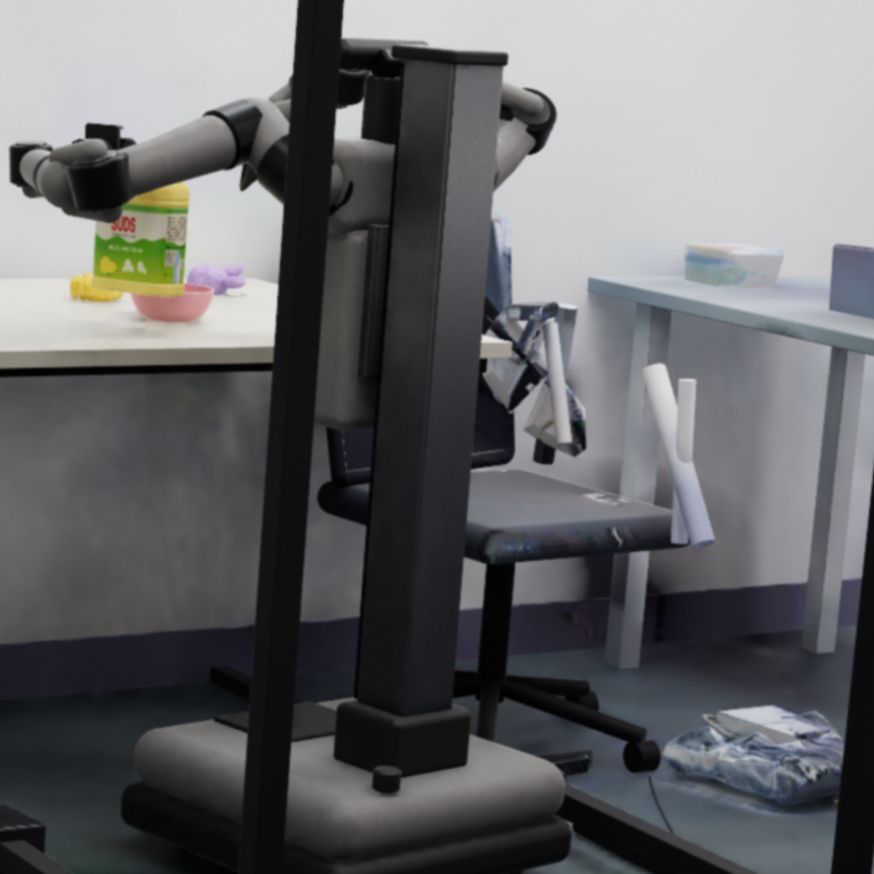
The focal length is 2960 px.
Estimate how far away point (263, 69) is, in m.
5.29
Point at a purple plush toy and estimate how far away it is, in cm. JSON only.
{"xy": [197, 275], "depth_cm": 505.3}
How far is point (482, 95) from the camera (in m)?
4.10
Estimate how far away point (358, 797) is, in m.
4.11
